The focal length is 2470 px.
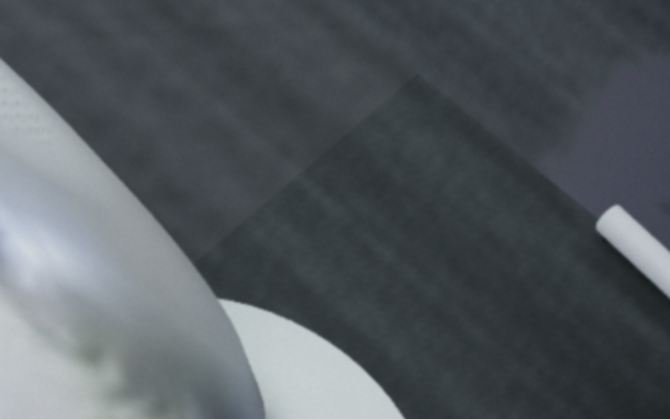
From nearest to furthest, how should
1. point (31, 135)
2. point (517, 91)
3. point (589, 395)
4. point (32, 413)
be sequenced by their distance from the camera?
point (32, 413)
point (31, 135)
point (589, 395)
point (517, 91)

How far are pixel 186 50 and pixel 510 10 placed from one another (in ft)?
0.726

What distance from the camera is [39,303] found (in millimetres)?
343

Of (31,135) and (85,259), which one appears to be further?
(31,135)

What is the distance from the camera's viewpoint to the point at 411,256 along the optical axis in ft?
5.171

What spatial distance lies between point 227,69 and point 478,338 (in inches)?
10.24

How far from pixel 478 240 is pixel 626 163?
11.3 cm

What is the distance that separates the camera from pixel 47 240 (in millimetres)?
353

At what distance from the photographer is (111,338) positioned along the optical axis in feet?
1.142

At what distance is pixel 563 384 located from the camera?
5.016 ft

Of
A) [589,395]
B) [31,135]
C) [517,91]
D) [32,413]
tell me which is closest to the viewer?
[32,413]

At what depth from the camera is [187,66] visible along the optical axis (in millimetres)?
1653

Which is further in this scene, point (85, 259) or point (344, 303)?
point (344, 303)

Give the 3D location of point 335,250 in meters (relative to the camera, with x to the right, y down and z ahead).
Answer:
(0.000, 0.026, 1.579)

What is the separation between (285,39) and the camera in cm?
166.4

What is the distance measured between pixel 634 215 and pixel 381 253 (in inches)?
6.49

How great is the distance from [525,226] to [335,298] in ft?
0.436

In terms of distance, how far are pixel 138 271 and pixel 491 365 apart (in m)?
1.175

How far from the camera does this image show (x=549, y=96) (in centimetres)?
164.0

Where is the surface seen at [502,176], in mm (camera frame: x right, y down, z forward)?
(109, -21, 1607)

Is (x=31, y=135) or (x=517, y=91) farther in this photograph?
(x=517, y=91)

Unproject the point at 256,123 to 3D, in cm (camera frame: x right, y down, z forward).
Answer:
(-5.2, -5.6, 162.9)

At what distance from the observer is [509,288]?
1.564 meters
